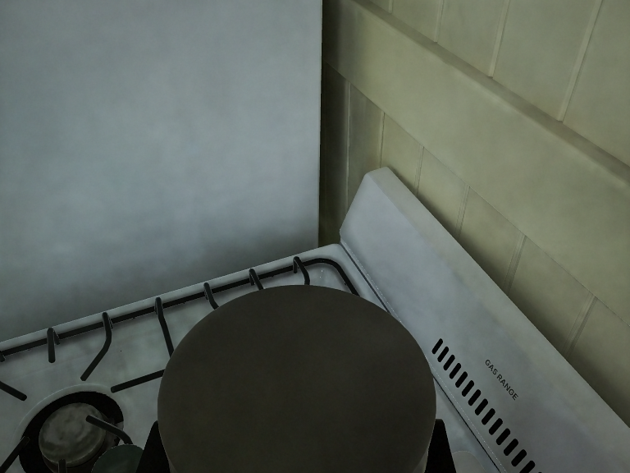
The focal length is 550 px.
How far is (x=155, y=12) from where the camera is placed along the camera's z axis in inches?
20.47

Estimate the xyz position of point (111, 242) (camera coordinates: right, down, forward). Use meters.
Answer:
(-0.242, 0.007, 0.656)

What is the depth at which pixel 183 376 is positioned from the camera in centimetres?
8.9

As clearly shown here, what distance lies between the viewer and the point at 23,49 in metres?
0.491

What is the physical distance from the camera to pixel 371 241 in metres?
0.677

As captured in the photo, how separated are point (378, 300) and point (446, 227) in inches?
4.75

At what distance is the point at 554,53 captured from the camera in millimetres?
416

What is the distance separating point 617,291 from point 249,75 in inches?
16.28

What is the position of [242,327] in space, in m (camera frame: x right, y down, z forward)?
(-0.013, 0.016, 0.097)

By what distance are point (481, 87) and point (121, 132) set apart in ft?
1.184

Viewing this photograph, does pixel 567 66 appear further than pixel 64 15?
No

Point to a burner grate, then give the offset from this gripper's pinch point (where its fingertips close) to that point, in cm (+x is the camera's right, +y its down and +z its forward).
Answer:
[51, 347], offset (-27.4, 7.4, 46.5)

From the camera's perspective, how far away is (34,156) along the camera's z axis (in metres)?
0.553

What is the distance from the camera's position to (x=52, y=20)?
19.16 inches

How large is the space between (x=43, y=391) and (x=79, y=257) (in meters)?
0.153

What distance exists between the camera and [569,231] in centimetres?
43.3

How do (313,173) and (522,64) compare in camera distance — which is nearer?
(522,64)

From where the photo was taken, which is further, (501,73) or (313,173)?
(313,173)
